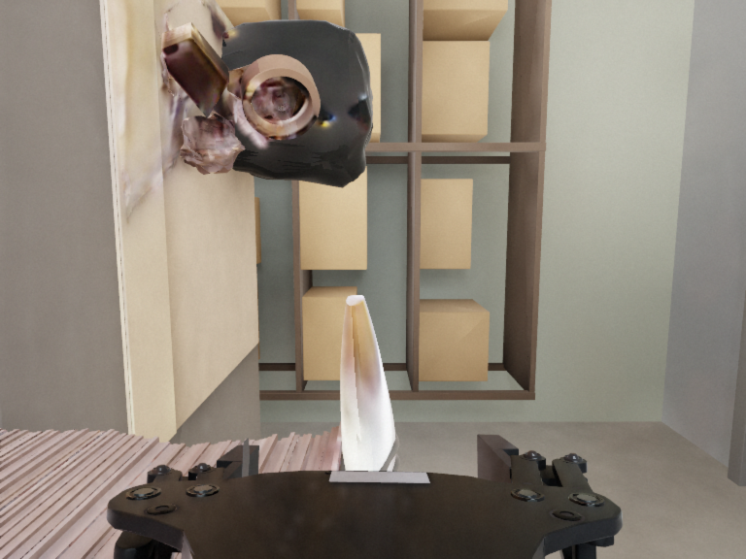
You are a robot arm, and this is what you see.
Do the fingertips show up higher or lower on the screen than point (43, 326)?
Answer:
In the picture, the fingertips appear lower than point (43, 326).
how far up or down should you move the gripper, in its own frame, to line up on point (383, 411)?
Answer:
1.1 cm up relative to the gripper axis.
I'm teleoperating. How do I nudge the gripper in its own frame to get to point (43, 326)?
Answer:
The move is 25.9 cm to the left, 4.7 cm up and 21.5 cm forward.
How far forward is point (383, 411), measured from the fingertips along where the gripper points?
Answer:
3.1 cm ahead.
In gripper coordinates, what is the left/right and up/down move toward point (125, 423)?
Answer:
To center point (125, 423) on the tool axis, the gripper moves 25.9 cm to the left and 5.4 cm down.
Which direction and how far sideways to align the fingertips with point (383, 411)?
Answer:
About 0.6 cm to the right.
